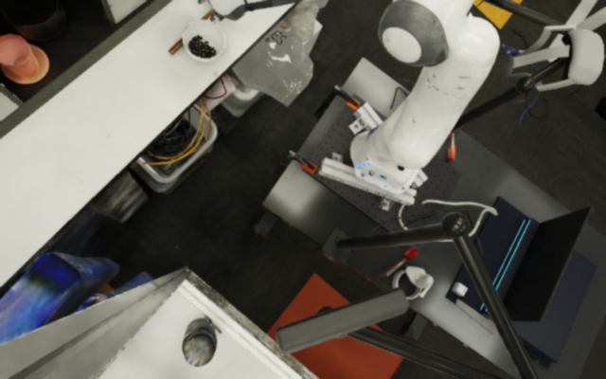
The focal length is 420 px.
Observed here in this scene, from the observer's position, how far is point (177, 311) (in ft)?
3.93

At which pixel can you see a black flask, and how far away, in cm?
(202, 343), 97.8 cm

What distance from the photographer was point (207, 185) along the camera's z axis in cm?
201.7

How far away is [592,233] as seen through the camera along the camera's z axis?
1491mm

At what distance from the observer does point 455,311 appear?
1.33 m

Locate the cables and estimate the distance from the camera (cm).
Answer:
(181, 148), 141.9 cm

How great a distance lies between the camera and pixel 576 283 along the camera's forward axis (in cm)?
138.9

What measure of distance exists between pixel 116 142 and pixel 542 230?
130.0 cm

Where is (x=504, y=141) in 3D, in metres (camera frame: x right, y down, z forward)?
(1.150, -0.273, 2.417)

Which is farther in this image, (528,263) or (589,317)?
(589,317)

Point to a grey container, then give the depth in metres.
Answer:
(148, 168), 1.346 metres

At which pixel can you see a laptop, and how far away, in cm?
(534, 297), 115.7 cm

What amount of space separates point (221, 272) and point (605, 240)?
60.57 inches

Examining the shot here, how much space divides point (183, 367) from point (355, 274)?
1.10 metres

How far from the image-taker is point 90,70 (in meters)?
1.13

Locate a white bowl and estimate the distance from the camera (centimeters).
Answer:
(206, 30), 120.4 centimeters

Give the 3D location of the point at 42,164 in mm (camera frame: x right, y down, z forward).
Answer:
(-658, -63, 1067)

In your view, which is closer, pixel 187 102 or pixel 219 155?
pixel 187 102

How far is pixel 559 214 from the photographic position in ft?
4.83

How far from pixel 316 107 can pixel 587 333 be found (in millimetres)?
1490

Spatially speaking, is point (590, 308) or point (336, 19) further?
point (336, 19)

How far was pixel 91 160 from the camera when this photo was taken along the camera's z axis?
109.4 cm
